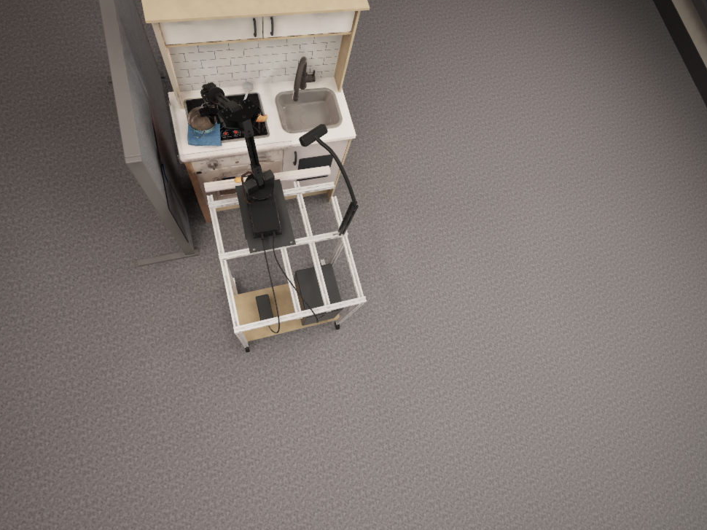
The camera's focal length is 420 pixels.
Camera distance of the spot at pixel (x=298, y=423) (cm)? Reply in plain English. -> Maybe 193 cm.
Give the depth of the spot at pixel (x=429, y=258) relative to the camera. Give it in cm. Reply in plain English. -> The camera is 228 cm from the spot at pixel (x=429, y=258).
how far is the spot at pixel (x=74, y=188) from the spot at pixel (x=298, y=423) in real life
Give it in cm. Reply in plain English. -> Close to 155 cm.
